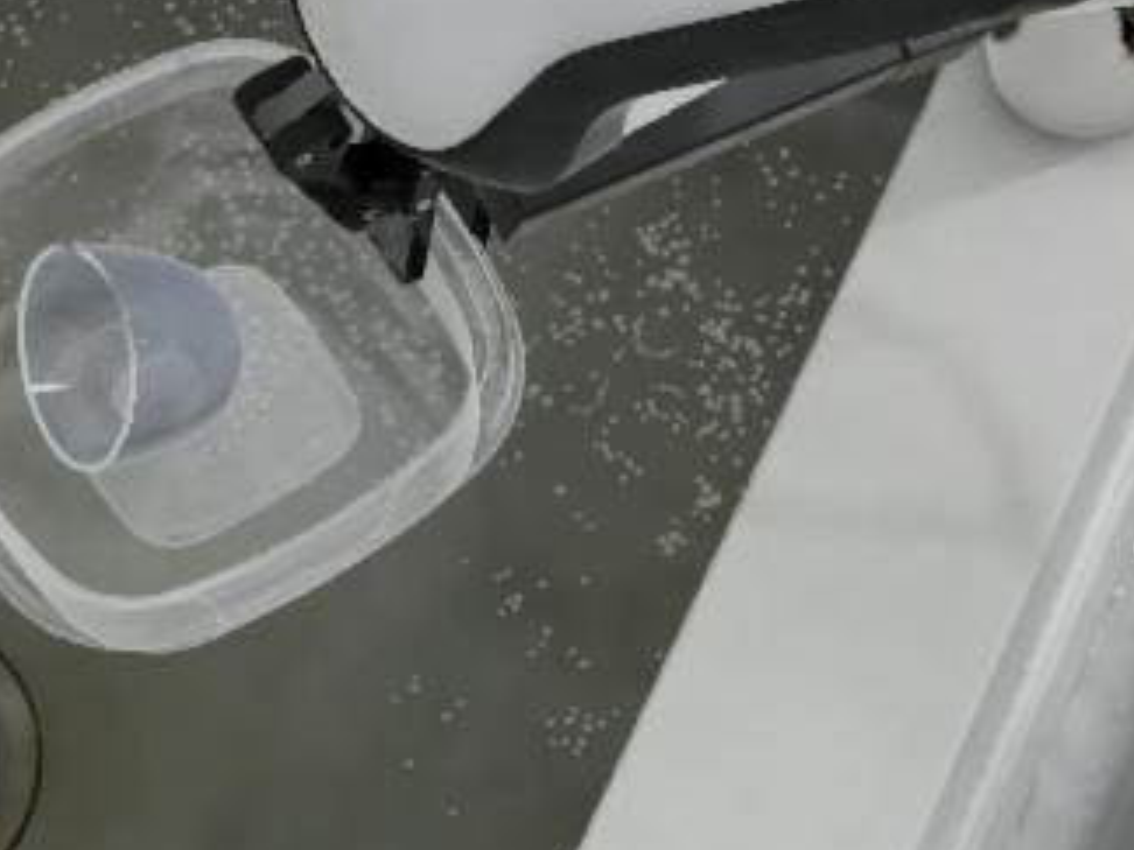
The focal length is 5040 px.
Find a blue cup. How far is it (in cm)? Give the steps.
Position in the image: (148, 309)
Edge pixels: (131, 248), (131, 461)
Apparent span = 461 - 248 = 213 px
Real span ≈ 5.9 cm
Depth = focal length × real span / apparent span = 5040 × 5.9 / 213 = 139.6 cm
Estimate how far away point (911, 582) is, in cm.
138.3
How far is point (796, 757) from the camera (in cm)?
136.1
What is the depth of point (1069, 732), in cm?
164.8
